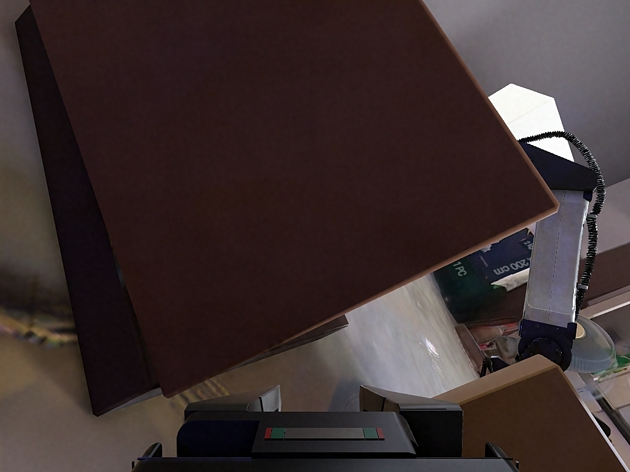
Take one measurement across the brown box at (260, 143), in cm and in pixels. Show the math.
Physical size: about 19.0 cm
Endpoints: (96, 200), (471, 72)
Size in the image = sqrt((471 - 96)^2 + (200 - 72)^2) = 396 px
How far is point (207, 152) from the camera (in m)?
0.168
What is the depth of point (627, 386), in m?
1.520
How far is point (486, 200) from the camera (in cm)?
12.3
